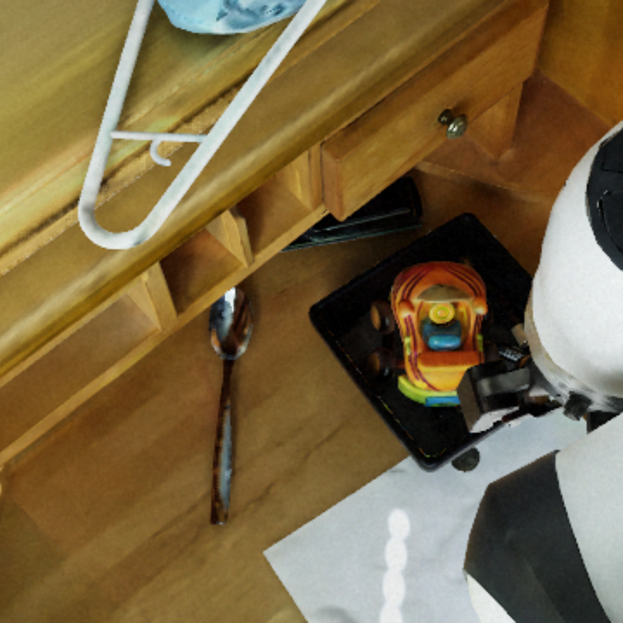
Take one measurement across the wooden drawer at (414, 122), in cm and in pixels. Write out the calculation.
Physical size ≈ 21.2 cm
Opposite edges: (322, 191), (545, 25)
Size in pixels = sqrt((545 - 322)^2 + (191 - 25)^2) = 278 px
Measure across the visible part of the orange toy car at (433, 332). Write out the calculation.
Physical size ≈ 12.0 cm
Opposite edges: (433, 261), (433, 406)
Size in pixels = 406 - 261 = 145 px
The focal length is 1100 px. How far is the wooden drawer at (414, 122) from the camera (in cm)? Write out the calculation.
Distance = focal length * physical size / size in pixels = 1100 * 21.2 / 278 = 83.9 cm
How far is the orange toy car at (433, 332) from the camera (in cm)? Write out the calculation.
Distance = focal length * physical size / size in pixels = 1100 * 12.0 / 145 = 91.0 cm
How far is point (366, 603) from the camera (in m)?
0.84
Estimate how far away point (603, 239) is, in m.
0.35
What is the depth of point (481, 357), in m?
0.88
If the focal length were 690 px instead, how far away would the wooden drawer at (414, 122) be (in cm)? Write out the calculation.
Distance = focal length * physical size / size in pixels = 690 * 21.2 / 278 = 52.6 cm
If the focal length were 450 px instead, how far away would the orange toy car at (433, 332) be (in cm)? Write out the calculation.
Distance = focal length * physical size / size in pixels = 450 * 12.0 / 145 = 37.2 cm
